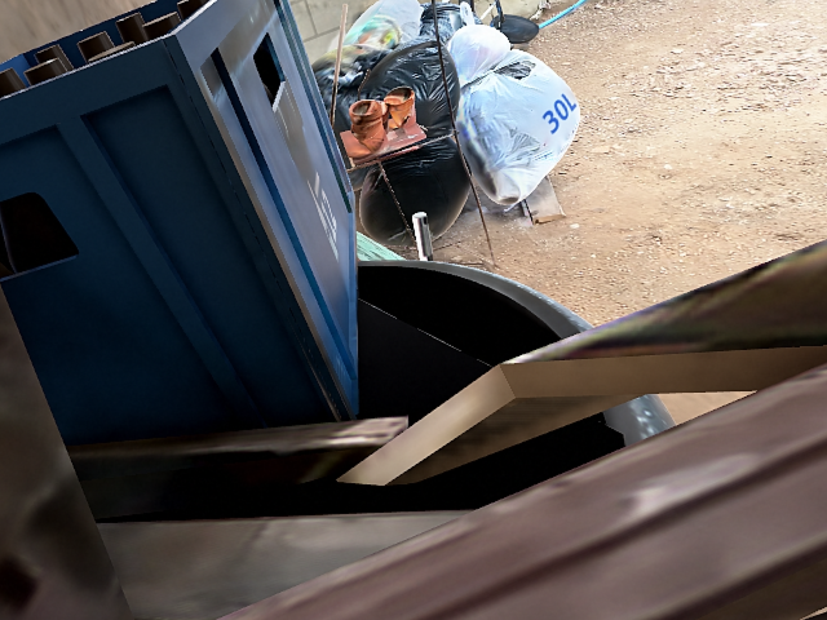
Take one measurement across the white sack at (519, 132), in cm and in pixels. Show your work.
Physical span: about 45.3 cm
Edge pixels: (467, 80), (553, 166)
Span in the image = sqrt((553 - 467)^2 + (166 - 80)^2) = 122 px
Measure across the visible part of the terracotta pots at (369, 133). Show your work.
Physical span: about 15.4 cm
Edge pixels: (362, 99), (373, 153)
Span in the image = sqrt((373 - 362)^2 + (153 - 99)^2) = 55 px
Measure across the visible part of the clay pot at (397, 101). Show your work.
Physical span: about 12.2 cm
Edge pixels: (398, 86), (401, 127)
Span in the image = sqrt((401 - 398)^2 + (127 - 86)^2) = 41 px
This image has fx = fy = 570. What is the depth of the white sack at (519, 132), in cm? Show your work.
Distance from the camera = focal length * physical span / span in the image = 570 * 45.3 / 122 = 211.6 cm
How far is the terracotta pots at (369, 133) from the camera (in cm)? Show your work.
Distance from the camera = focal length * physical span / span in the image = 570 * 15.4 / 55 = 159.6 cm
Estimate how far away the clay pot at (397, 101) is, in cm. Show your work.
Distance from the camera = focal length * physical span / span in the image = 570 * 12.2 / 41 = 169.6 cm
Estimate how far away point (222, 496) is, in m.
0.346
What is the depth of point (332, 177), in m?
0.574
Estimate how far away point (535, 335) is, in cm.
48.5
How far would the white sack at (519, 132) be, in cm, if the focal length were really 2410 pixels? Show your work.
Distance from the camera = focal length * physical span / span in the image = 2410 * 45.3 / 122 = 894.9 cm
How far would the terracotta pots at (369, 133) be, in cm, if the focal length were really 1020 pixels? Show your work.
Distance from the camera = focal length * physical span / span in the image = 1020 * 15.4 / 55 = 285.6 cm
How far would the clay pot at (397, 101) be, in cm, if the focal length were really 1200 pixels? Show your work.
Distance from the camera = focal length * physical span / span in the image = 1200 * 12.2 / 41 = 357.1 cm
